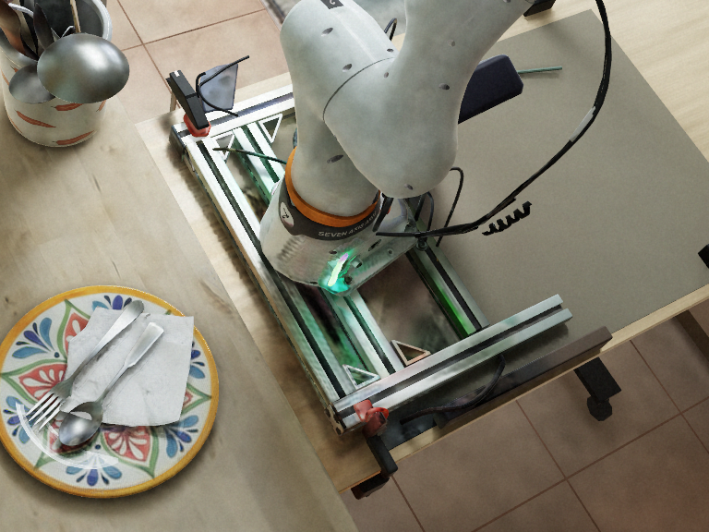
<question>Depth ordering question: point <587, 187> in front of the metal ladle at <91, 81> relative to the camera? Answer in JSON.</question>
<answer>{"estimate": false}</answer>
<question>Which of point <150, 385> or point <511, 507> is the shorter distance from the camera? Answer in JSON.</question>
<answer>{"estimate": "point <150, 385>"}</answer>
<question>Tell me the distance from the camera to the patterned plate at <24, 374>. I need it in inches. Answer in JSON.</question>
<answer>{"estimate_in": 47.3}</answer>
<question>Compute the depth of point <513, 469> in camera coordinates. I need it in inches. Answer in JSON.</question>
<answer>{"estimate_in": 91.2}</answer>
<question>Compute the depth of point <360, 47> in camera coordinates. I need it in inches. Answer in JSON.</question>
<answer>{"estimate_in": 42.4}</answer>
<question>How far is the metal ladle at <91, 81> located from the patterned plate at <24, 374>, in inches? Answer in JSON.</question>
<answer>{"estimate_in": 14.3}</answer>
